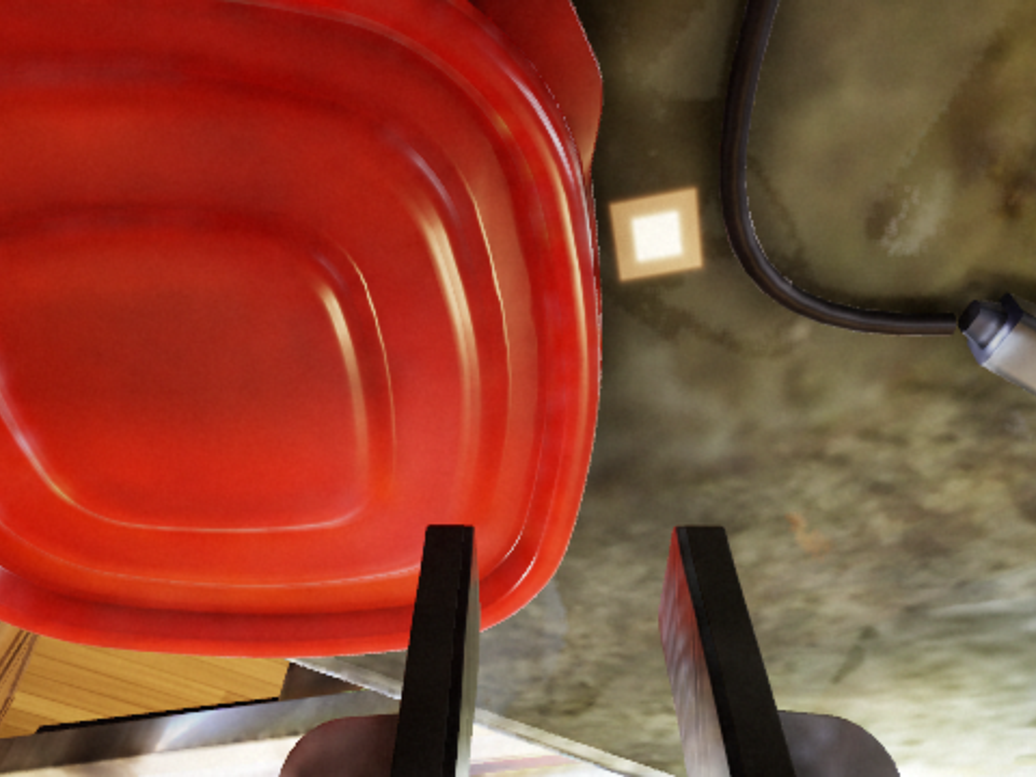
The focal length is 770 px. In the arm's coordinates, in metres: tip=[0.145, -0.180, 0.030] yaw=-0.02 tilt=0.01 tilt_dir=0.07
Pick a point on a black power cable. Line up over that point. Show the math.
Black power cable: pixel (1019, 324)
Going straight down, the gripper lands at: (561, 398)
Gap right in the image ≈ 0.081 m
Gap up in the image ≈ 0.018 m
Image right, in the arm's axes = (cos(yaw), sin(yaw)) = (cos(-0.02), sin(-0.02)) = (1.000, -0.020)
Image up, in the arm's axes = (-sin(yaw), cos(yaw)) = (0.020, 1.000)
Move = gap right * image right + gap up * image up = 0.081 * (1.000, -0.020) + 0.018 * (0.020, 1.000) = (0.081, 0.016) m
Target = tip + move = (0.145, -0.180) + (0.081, 0.016) = (0.226, -0.164) m
Length of the move = sqrt(0.081^2 + 0.016^2) = 0.083 m
Lined up to begin with (within 0.02 m)? 0.083 >= 0.02, so no
